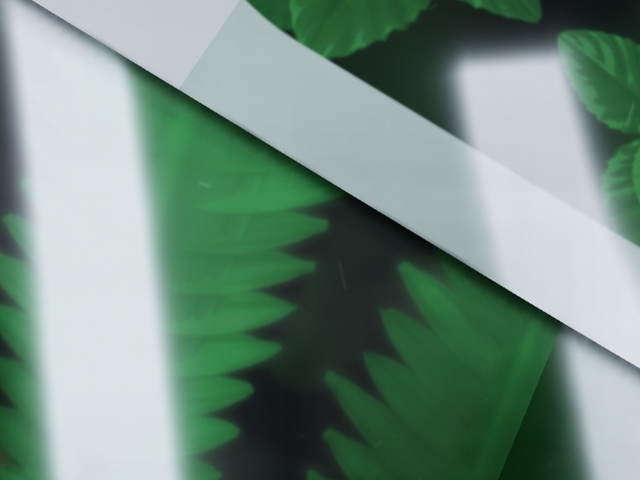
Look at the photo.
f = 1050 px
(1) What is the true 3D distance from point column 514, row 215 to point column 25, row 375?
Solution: Close to 53 mm.
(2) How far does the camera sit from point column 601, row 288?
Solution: Roughly 108 mm from the viewpoint.
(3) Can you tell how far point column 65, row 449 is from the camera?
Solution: It's 108 mm away.
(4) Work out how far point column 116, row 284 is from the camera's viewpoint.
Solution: 110 mm or so.
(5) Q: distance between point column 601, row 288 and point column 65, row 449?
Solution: I'd say 57 mm.
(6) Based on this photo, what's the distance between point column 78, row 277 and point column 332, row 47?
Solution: ~36 mm
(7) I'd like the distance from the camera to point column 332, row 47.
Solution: Point column 332, row 47 sits about 110 mm away.
